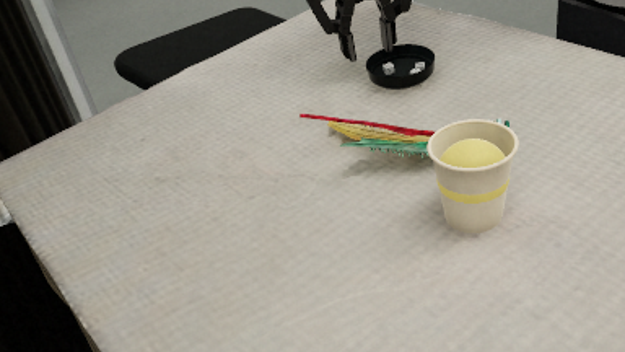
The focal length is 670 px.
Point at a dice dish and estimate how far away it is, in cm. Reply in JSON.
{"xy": [406, 62], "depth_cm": 83.4}
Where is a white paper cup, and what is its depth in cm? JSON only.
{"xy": [472, 181], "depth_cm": 53.9}
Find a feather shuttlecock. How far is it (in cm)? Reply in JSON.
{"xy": [354, 131], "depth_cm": 72.7}
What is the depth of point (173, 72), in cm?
154.7
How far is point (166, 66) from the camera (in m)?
1.582
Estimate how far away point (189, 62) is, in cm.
157.1
